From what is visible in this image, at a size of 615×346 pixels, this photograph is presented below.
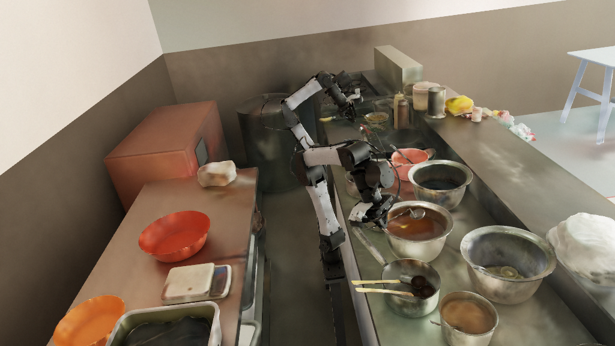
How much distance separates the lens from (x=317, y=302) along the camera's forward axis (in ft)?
7.56

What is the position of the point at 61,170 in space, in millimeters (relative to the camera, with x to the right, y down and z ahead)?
(-1262, -14, 1931)

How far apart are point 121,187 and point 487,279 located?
2.06 meters

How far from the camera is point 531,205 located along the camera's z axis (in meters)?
1.39

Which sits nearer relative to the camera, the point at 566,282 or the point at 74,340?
the point at 566,282

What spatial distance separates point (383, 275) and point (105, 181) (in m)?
1.88

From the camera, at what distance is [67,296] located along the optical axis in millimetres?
1845

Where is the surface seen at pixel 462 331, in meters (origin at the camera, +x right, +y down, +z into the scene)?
(0.430, 0.440, 1.046)

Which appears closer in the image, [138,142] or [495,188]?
[495,188]

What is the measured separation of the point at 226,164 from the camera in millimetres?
2095

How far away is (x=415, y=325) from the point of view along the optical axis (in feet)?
3.80

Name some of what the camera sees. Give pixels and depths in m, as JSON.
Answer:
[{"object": "kitchen scale", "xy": [176, 290], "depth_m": 1.354}, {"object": "red basin", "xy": [183, 233], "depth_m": 1.716}]

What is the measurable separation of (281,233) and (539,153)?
1.84 metres

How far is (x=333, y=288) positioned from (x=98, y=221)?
1521 mm

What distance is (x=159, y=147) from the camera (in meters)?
2.27

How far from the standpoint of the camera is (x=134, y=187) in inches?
90.76

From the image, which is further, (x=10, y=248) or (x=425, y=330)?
(x=10, y=248)

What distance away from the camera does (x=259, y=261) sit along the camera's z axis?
6.644 feet
